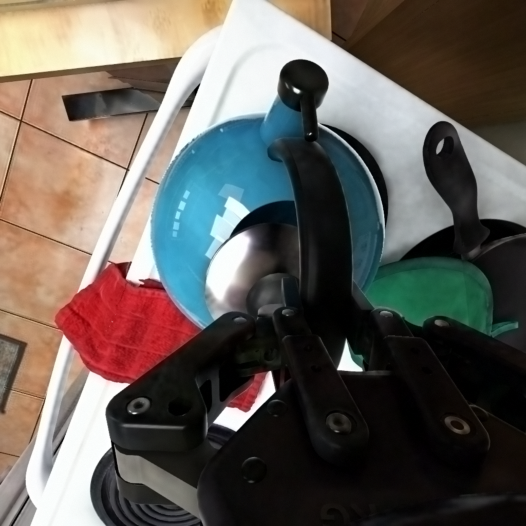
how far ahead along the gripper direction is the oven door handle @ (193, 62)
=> 0.237 metres
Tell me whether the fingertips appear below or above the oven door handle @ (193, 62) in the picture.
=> Below
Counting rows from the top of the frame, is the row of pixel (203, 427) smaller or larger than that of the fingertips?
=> Larger
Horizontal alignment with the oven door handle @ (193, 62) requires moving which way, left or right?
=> Left
